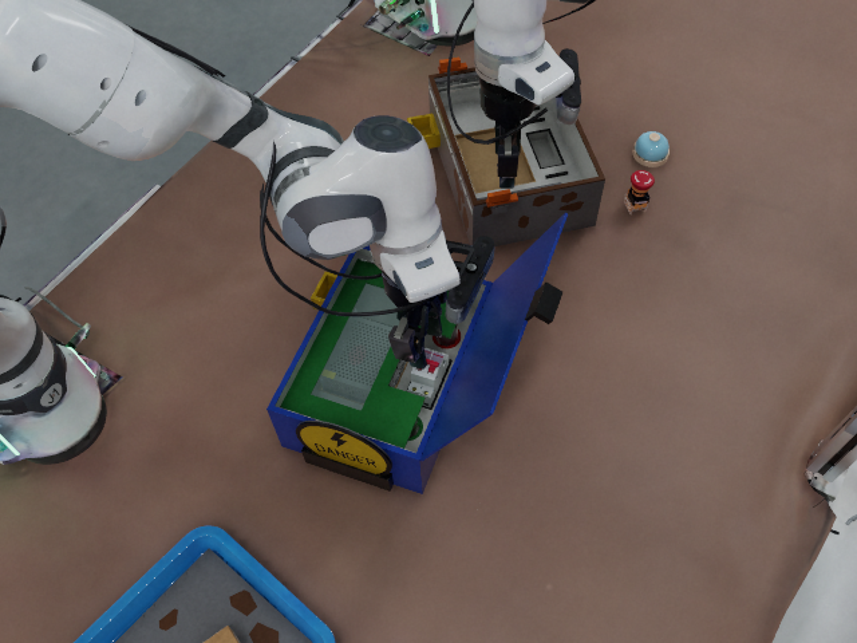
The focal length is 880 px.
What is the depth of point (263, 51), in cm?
281.2
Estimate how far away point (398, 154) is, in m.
0.909
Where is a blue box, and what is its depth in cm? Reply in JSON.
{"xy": [477, 391], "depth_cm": 106.1}
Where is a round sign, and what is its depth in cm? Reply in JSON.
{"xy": [352, 449], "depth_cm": 118.1}
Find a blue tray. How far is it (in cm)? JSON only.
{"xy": [296, 612], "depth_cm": 113.0}
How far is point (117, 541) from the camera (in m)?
1.206
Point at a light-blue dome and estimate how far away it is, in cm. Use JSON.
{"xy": [648, 148], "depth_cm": 157.3}
